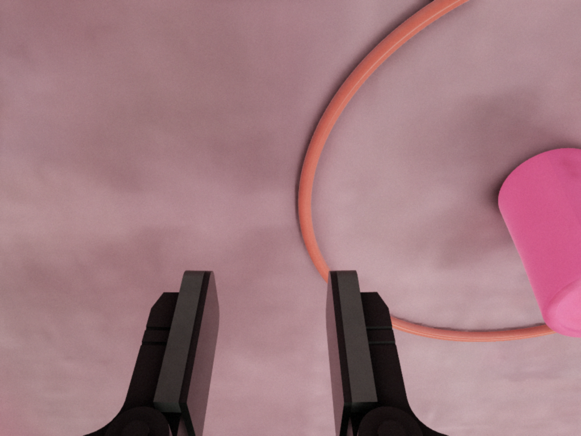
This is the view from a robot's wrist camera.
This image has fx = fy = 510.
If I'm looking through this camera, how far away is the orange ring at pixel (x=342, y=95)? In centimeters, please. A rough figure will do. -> 13cm.
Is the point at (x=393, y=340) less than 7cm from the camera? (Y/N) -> N.
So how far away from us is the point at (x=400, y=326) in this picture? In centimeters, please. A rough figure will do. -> 20cm.
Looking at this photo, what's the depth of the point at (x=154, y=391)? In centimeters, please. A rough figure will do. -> 11cm.
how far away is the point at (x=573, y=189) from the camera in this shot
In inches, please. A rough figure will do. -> 5in.
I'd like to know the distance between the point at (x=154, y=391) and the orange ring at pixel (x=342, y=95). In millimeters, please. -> 83mm.
